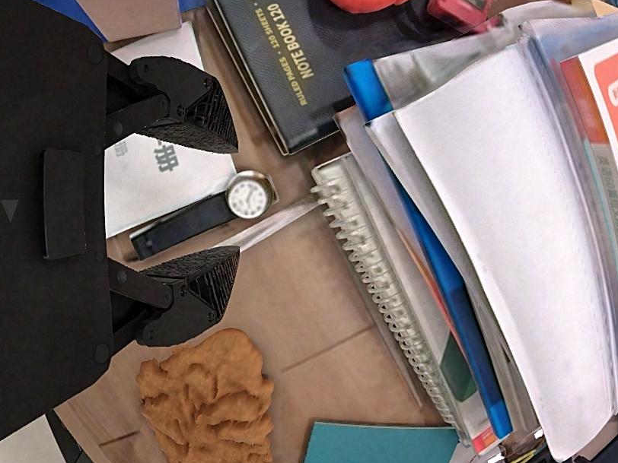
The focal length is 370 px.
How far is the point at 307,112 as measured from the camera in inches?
9.67

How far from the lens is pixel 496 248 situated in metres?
0.18

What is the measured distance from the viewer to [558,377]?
19.5 centimetres

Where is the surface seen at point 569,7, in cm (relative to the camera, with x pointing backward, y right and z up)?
(-20.6, 20.3, 18.3)

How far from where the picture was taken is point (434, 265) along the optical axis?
21.4 centimetres

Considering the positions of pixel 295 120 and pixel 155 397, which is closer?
pixel 295 120

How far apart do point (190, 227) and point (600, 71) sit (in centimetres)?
28.2

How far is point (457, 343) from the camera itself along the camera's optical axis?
25.4cm

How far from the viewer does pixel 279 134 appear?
0.25 meters

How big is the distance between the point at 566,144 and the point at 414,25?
0.15 metres

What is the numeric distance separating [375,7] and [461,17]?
6.9 centimetres

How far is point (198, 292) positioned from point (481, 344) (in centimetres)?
18.6

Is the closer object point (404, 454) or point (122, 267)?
point (122, 267)

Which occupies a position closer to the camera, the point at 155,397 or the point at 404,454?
the point at 155,397

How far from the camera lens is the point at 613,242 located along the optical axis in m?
0.17

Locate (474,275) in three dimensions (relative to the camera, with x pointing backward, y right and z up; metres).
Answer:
(-0.194, 0.093, -0.025)

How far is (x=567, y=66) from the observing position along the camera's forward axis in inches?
5.63
